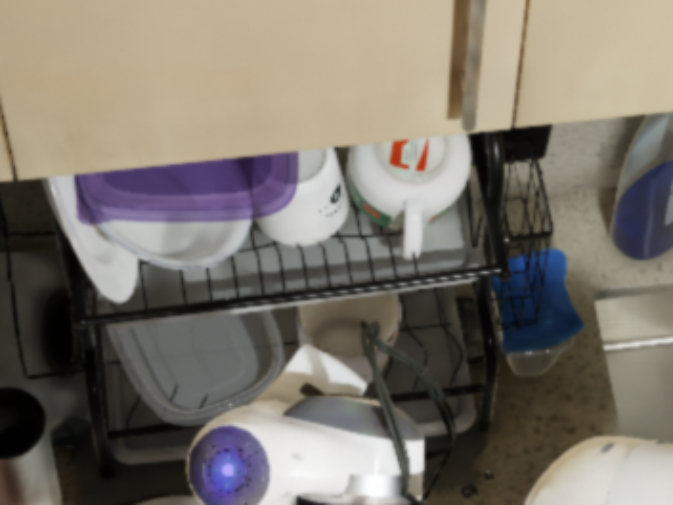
Query: Is the spot at (266,18) nearer the camera than the black dish rack at (496,247), or is it the reverse?
Result: the spot at (266,18)
Query: The spot at (129,94) is how far from the camera? I need it in meters.
Result: 1.86 m
Query: Estimate depth: the spot at (362,454). I need it in meters.
Result: 1.77 m
Query: Give me the difference in range between the spot at (46,272) and the spot at (419,175), the first being farther. I need it in meters.
Result: 0.36 m
Query: Camera distance of the spot at (35,351)? I need it in meters.
Result: 2.49 m
Query: Estimate how far the black dish rack at (496,247) lies from the spot at (599,299) in the physical scene. I need it in meters.
Result: 0.41 m
